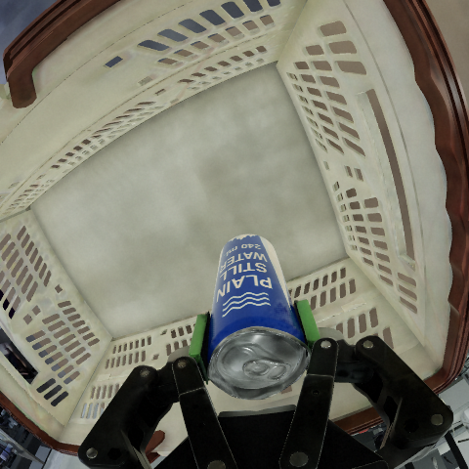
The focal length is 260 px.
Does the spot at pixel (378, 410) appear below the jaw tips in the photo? Yes.
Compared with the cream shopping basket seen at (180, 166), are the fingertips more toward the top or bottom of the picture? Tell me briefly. The fingertips are nearer the bottom of the picture than the cream shopping basket seen at (180, 166).
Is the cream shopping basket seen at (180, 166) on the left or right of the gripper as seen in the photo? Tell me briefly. The cream shopping basket seen at (180, 166)? left.
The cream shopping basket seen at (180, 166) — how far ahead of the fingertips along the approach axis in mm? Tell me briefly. 141mm.
